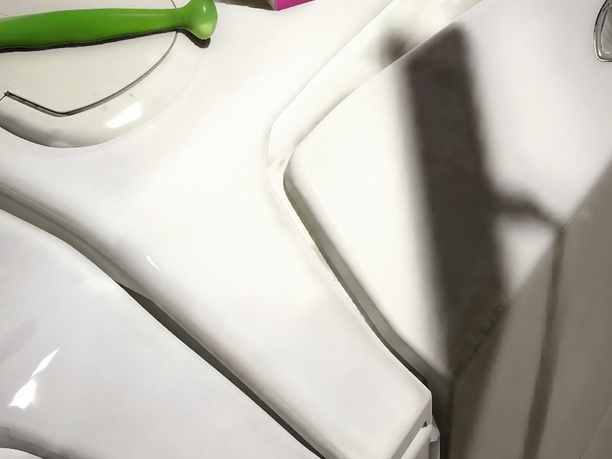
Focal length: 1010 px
Relative to the camera, pixel [35, 200] sits at a depth of 0.460 metres.
Between pixel [12, 259] and pixel [267, 55], the one more in the foreground is pixel [12, 259].
Pixel [567, 407] sits 0.746 metres from the camera.
